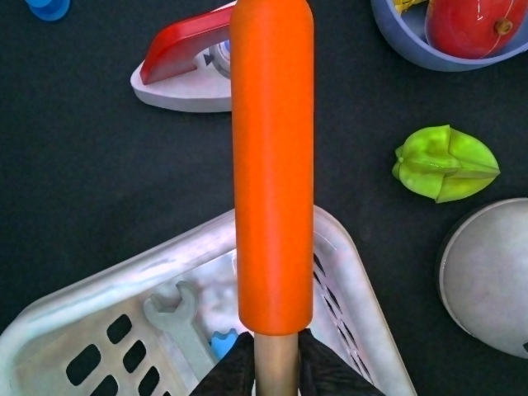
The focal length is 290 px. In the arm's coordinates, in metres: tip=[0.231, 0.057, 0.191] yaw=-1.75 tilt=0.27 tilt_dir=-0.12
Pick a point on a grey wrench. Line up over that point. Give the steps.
Grey wrench: at (171, 319)
Spot straight below the gripper: (270, 226)
Offset right in the picture ≈ -0.081 m
Offset up in the picture ≈ -0.074 m
Picture right, in the arm's axes = (cos(yaw), sin(yaw)) = (cos(-1.75), sin(-1.75)) = (-0.178, -0.984)
Picture up, in the arm's axes = (-sin(yaw), cos(yaw)) = (0.984, -0.178)
Move = offset right * picture right + offset up * picture up = -0.081 * (-0.178, -0.984) + (-0.074) * (0.984, -0.178) = (-0.058, 0.093) m
New position = tip + move = (0.231, 0.057) + (-0.058, 0.093) = (0.173, 0.150) m
Distance to move = sqrt((-0.058)^2 + 0.093^2) = 0.110 m
Lined up to begin with (within 0.02 m)? 0.110 >= 0.02, so no
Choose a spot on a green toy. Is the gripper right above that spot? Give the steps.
Green toy: at (426, 167)
Spot straight below the gripper: (270, 226)
Offset right in the picture ≈ 0.106 m
Offset up in the picture ≈ 0.050 m
Picture right, in the arm's axes = (cos(yaw), sin(yaw)) = (cos(-1.75), sin(-1.75)) = (-0.178, -0.984)
Picture up, in the arm's axes = (-sin(yaw), cos(yaw)) = (0.984, -0.178)
Move = offset right * picture right + offset up * picture up = 0.106 * (-0.178, -0.984) + 0.050 * (0.984, -0.178) = (0.030, -0.113) m
New position = tip + move = (0.231, 0.057) + (0.030, -0.113) = (0.261, -0.056) m
Distance to move = sqrt(0.030^2 + (-0.113)^2) = 0.117 m
Lined up (within 0.02 m)? 0.117 >= 0.02, so no
